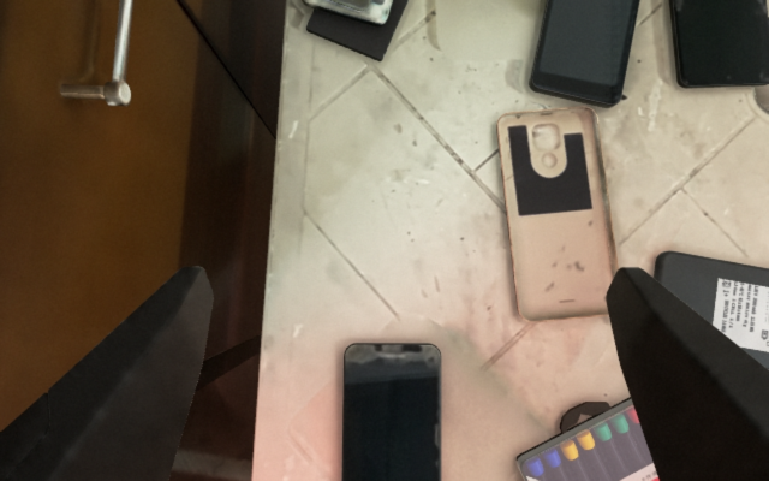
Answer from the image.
| the black rectangular slab at (368, 43) side-to-side offset from the jaws (centimetres; use signs: + is right) | -1.8 |
| camera range to the black rectangular slab at (368, 43) (centimetres) | 37.6 |
| the beige phone back cover at (543, 237) lateral side vs the fingertips | right |
| TCP lateral offset to the black phone at (595, 49) (centimetres; positive means right) | +15.8 |
| required lateral move for the metallic rectangular slab at (376, 17) | left |
| forward gap from the jaw tips along the tool axis to the phone at (403, 379) (centimetres) | 11.6 |
